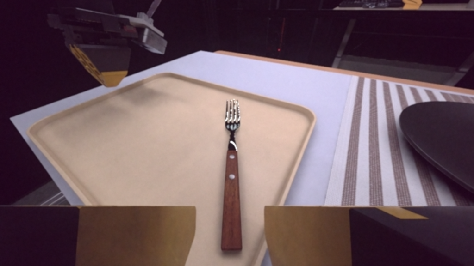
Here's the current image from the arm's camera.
> How much should the hand move up or down, in its own frame, to line up with the fork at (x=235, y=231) in millimeters?
32 mm down.
> Fingertips to the point at (x=139, y=79), what's the distance in millimeters?
441 mm.
> what in-plane offset gets the end effector aligned with the point at (x=202, y=255) in the wrist cam view
(in millimeters)
23 mm to the left / 49 mm down.
> Tell me how to nudge the arm so it's aiming right at the point at (x=211, y=170). (in millimeters)
25 mm to the left / 7 mm up.
> How far to the side of the end effector does the fork lie in millimeters?
3 mm to the right.
> Going 20 mm along the direction the fingers point: short of the fork still?
Yes.
> What's the forward offset of the point at (x=211, y=170) from the fingertips along the tool axis in millimeters?
98 mm.
